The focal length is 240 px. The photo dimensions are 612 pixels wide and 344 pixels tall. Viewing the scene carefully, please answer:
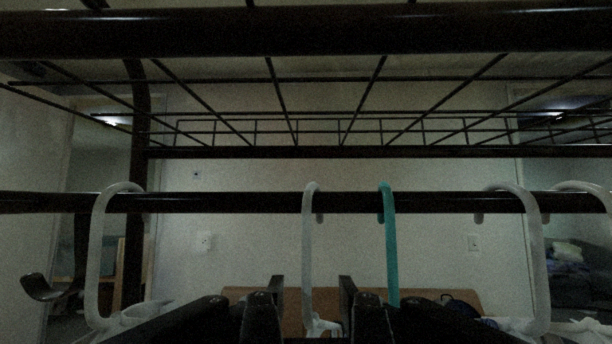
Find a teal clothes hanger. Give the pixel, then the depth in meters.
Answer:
(390,258), 0.150 meters

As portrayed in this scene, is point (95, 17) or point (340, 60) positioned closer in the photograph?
point (95, 17)

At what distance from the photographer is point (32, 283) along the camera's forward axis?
0.226 m

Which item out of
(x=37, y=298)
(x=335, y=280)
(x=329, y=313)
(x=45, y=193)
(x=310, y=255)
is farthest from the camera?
(x=335, y=280)

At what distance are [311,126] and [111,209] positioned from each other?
6.081 ft

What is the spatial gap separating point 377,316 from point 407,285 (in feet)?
6.624

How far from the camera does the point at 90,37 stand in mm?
83

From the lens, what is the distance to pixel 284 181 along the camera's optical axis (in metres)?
1.926

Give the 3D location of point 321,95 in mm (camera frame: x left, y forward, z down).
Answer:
(-131, 2011, -649)

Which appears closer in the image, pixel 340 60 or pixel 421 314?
pixel 421 314

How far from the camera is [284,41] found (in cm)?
8.3

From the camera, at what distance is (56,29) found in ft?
0.269

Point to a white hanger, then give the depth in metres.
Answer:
(313, 331), 0.164 metres

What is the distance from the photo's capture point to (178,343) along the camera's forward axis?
81 millimetres

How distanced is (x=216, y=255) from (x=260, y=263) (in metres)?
0.360

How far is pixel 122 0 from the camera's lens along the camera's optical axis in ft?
4.320

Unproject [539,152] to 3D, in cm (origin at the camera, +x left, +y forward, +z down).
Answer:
(-27.4, 27.9, -2.3)

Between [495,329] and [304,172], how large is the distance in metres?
1.852

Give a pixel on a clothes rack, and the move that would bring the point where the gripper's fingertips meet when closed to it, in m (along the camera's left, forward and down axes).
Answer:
[454,23], offset (-0.046, -0.073, -0.125)

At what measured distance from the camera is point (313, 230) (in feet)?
6.112
